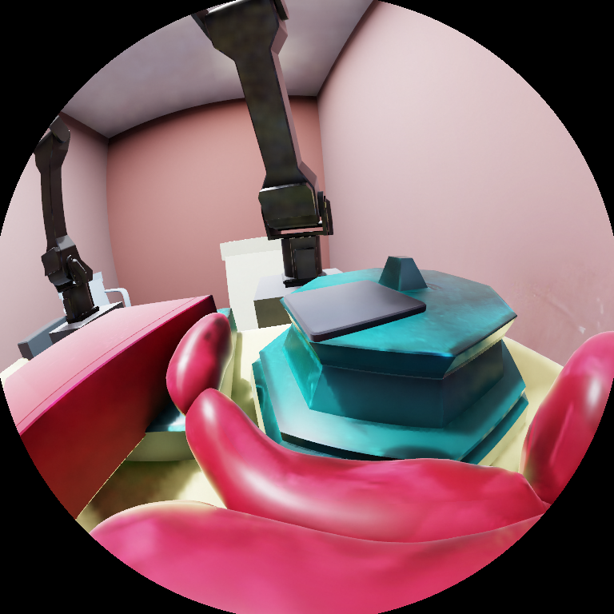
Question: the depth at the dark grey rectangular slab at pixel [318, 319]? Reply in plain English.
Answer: The depth is 64 millimeters.

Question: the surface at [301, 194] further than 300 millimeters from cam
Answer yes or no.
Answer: No

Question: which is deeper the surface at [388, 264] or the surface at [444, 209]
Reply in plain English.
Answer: The surface at [444, 209] is further away.

